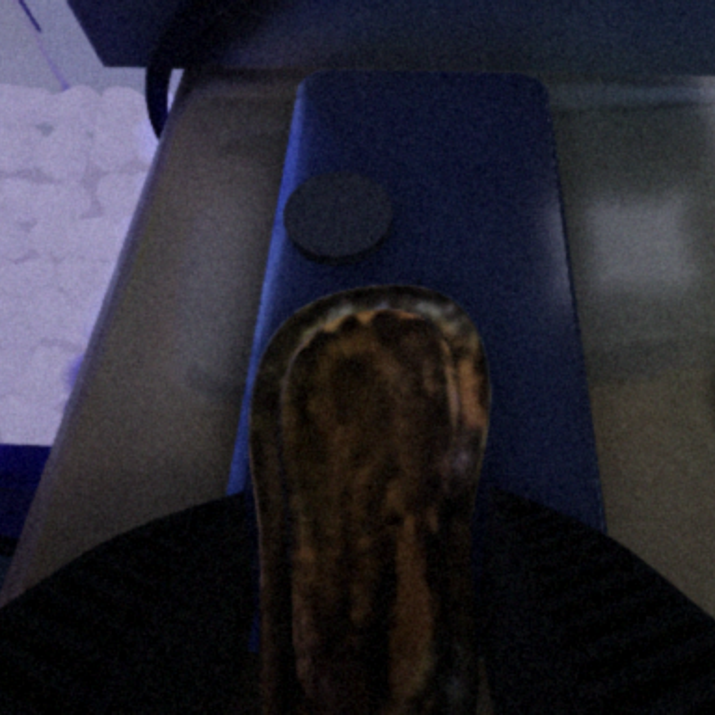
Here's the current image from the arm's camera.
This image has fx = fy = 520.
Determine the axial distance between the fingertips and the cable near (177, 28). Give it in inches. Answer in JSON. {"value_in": 4.3}
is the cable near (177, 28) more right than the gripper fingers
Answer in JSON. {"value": false}
